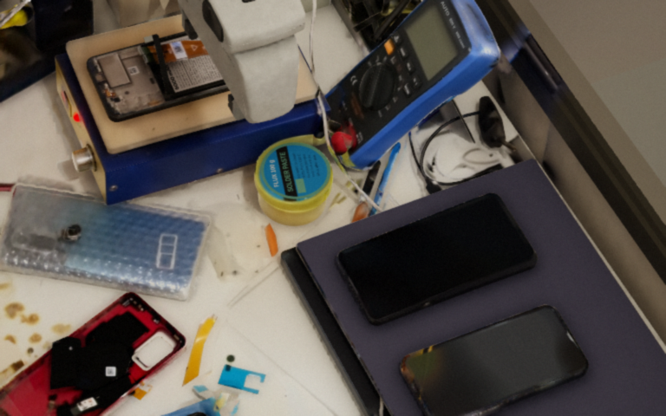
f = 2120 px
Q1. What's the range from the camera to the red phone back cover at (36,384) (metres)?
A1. 1.7

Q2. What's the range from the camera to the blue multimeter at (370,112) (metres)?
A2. 1.9

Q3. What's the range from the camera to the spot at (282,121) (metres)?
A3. 1.8

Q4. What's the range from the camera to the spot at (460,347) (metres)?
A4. 1.7

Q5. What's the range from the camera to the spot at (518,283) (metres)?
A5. 1.8

